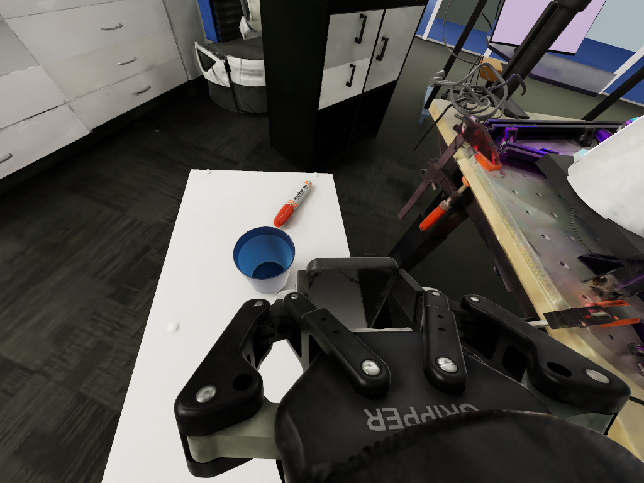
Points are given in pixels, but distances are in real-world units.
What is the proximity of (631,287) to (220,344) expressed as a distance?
0.378 metres

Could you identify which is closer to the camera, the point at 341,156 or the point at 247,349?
the point at 247,349

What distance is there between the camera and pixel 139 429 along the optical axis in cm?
22.7

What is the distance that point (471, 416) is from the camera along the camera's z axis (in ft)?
0.116

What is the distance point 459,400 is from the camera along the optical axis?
63mm

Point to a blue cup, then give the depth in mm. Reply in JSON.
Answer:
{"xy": [253, 254], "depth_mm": 314}

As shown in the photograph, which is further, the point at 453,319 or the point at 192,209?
the point at 192,209

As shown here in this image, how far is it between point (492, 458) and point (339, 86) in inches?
49.82

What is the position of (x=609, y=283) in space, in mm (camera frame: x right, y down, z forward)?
(304, 44, 224)

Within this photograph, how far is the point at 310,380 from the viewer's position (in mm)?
69

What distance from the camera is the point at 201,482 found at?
0.213 metres

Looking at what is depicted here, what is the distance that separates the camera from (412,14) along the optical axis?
1062 mm

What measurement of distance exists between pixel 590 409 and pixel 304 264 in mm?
312

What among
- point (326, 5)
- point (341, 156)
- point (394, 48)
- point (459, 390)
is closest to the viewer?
point (459, 390)

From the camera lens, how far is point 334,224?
412 mm

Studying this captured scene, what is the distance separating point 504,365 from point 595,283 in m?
0.262

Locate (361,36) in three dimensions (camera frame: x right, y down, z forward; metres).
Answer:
(0.164, -0.857, 0.885)

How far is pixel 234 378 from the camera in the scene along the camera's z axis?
0.067 metres
